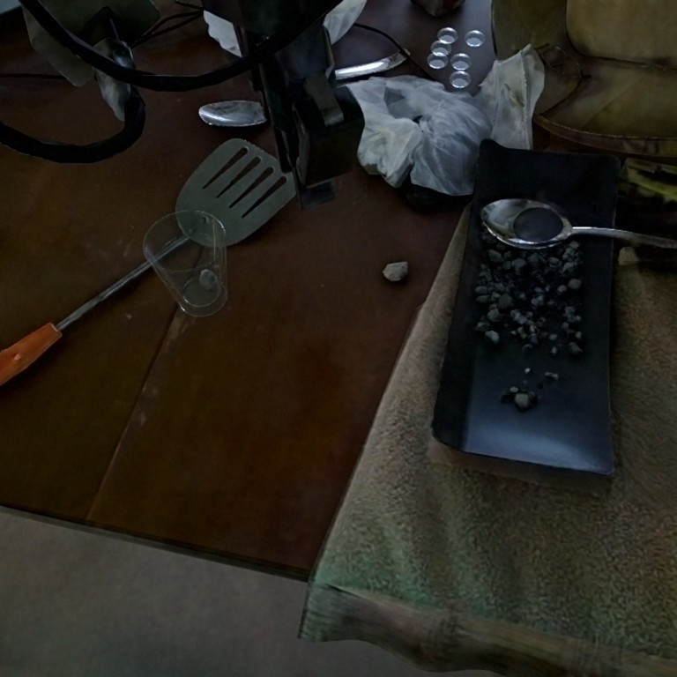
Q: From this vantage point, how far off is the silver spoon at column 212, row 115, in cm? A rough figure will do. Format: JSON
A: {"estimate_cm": 58}
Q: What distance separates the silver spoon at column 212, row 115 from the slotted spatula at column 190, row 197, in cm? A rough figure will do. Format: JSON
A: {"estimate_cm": 10}
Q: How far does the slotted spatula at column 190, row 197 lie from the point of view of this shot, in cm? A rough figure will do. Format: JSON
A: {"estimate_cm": 52}
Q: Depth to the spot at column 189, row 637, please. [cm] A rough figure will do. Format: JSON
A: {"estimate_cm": 108}
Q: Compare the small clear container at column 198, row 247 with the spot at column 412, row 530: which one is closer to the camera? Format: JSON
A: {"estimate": "spot at column 412, row 530"}
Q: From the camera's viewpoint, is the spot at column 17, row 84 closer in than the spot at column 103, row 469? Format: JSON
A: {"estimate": false}
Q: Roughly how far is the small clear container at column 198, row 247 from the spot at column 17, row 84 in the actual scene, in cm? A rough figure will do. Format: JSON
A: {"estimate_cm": 31}
